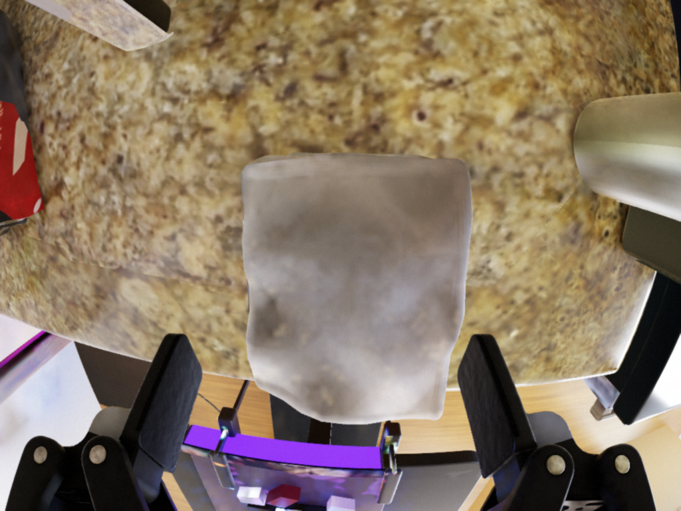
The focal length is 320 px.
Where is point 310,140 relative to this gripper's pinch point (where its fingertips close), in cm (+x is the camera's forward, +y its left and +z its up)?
(8.8, 1.4, 9.5)

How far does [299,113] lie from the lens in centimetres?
18.4

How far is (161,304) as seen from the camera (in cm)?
23.1

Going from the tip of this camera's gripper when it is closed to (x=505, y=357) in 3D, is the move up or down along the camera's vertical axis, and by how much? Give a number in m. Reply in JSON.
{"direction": "down", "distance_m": 0.062}

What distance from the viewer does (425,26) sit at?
0.533 ft

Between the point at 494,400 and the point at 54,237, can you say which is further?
the point at 54,237

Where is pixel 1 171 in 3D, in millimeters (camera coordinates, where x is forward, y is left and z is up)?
(151, 279, 69)

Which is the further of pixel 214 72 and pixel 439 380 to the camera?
pixel 214 72

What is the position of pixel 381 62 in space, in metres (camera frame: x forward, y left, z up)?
(0.172, -0.025, 0.119)

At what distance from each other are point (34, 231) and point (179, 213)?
189 mm

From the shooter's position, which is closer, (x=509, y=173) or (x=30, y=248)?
(x=509, y=173)

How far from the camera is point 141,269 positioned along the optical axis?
8.72 inches

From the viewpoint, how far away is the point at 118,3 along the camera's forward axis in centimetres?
8.3

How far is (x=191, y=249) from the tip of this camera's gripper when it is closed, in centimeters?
15.5

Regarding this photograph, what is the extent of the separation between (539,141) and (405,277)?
0.582ft

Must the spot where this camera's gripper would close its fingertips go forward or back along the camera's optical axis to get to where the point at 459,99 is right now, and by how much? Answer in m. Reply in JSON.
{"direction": "forward", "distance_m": 0.075}

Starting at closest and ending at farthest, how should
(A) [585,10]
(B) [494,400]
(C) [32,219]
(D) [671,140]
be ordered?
(B) [494,400], (D) [671,140], (A) [585,10], (C) [32,219]

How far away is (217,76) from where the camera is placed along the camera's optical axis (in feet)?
0.579

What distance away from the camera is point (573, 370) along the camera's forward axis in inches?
9.52

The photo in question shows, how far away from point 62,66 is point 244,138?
0.200 metres

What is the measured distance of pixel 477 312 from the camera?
223 mm

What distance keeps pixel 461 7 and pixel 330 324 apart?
0.689 ft

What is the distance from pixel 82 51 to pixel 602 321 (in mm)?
514

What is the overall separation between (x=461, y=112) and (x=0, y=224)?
377 mm

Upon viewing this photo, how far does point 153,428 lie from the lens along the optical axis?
62mm

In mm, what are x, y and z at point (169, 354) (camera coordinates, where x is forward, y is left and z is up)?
(77, 47, -27)

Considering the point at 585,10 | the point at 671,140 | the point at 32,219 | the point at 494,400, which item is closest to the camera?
the point at 494,400
